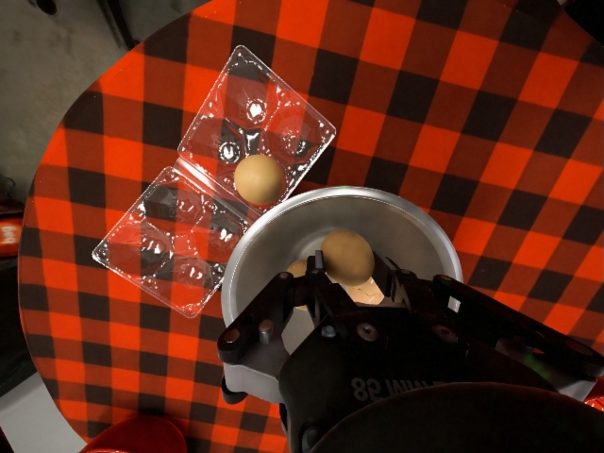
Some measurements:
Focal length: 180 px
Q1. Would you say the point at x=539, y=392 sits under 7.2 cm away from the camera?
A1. yes

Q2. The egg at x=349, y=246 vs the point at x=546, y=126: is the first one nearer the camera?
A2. yes

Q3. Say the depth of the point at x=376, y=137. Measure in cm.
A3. Around 18.8 cm.

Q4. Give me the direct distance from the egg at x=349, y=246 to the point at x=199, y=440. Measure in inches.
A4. I'd say 16.8 in.

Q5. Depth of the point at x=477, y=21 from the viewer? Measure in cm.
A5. Depth: 16.5 cm.

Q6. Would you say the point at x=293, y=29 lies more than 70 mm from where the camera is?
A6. yes

